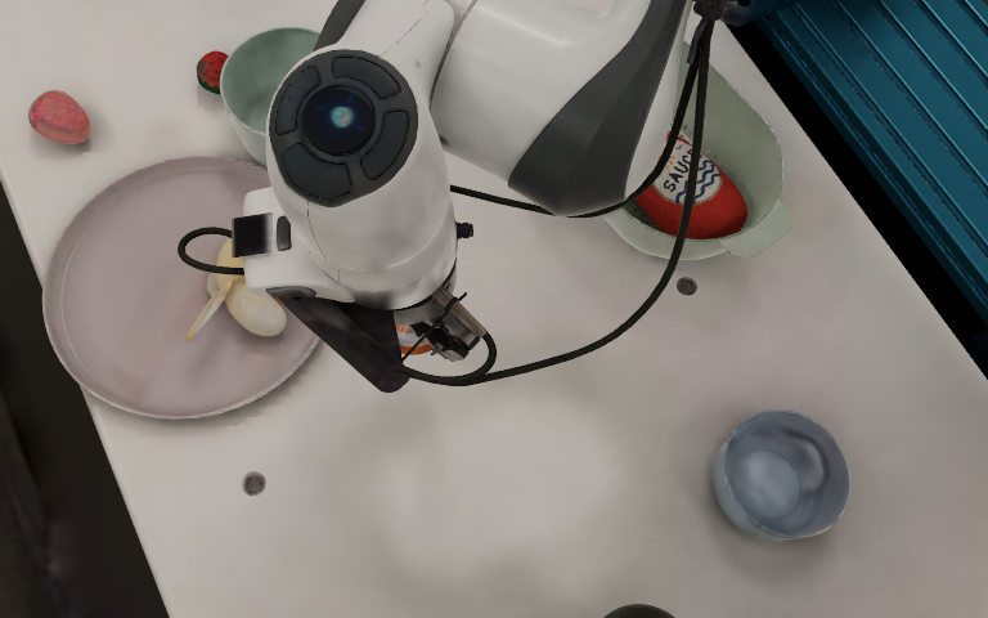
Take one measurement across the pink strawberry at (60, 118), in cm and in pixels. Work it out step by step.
Physical span: about 4.5 cm
Edge pixels: (43, 136), (77, 103)
Apparent span = sqrt((77 - 43)^2 + (136 - 103)^2) = 47 px
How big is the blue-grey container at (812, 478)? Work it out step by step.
Physical span: about 11.3 cm
Edge pixels: (734, 430), (831, 527)
Apparent span = sqrt((831 - 734)^2 + (527 - 430)^2) = 137 px
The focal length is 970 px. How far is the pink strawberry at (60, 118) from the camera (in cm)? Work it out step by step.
Depth = focal length * physical span / apparent span = 970 * 4.5 / 47 = 92.9 cm
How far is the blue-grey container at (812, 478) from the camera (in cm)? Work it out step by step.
Depth = focal length * physical span / apparent span = 970 * 11.3 / 137 = 80.0 cm
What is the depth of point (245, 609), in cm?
80.7
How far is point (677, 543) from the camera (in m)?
0.850
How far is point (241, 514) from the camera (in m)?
0.837
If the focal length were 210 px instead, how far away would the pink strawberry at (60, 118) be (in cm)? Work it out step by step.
Depth = focal length * physical span / apparent span = 210 * 4.5 / 47 = 20.1 cm
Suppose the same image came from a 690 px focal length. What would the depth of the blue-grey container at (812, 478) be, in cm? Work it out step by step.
Depth = focal length * physical span / apparent span = 690 * 11.3 / 137 = 56.9 cm
